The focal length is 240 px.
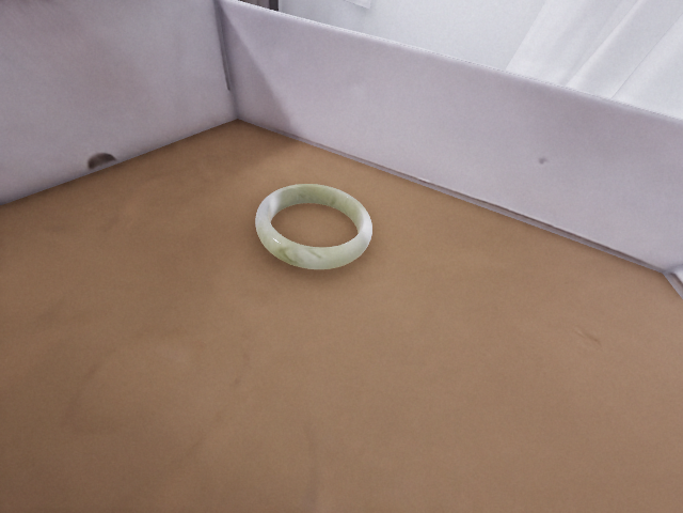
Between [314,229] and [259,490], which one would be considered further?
[314,229]

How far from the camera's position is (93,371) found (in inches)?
3.76

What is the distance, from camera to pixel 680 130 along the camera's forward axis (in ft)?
0.51

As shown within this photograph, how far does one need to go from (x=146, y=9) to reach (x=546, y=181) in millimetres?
333

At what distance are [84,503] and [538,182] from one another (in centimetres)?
31.4

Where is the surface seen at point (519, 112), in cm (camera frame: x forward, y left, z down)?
(18.1, -13.5, -10.9)

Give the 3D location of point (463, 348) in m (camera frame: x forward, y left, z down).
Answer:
(0.130, -0.066, 0.050)

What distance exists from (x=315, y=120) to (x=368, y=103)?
0.197ft

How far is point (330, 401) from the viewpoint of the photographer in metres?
0.10

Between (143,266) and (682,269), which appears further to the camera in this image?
(682,269)

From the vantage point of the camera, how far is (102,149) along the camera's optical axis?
17.6cm

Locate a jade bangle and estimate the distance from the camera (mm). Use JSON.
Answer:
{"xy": [278, 202], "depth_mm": 171}

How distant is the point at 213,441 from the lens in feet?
0.29

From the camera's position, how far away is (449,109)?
0.642 ft

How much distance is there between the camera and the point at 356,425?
9.8 cm

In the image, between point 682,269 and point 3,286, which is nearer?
point 3,286

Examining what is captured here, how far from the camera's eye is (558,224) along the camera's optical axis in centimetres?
22.1

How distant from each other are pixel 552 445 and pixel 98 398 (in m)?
0.19
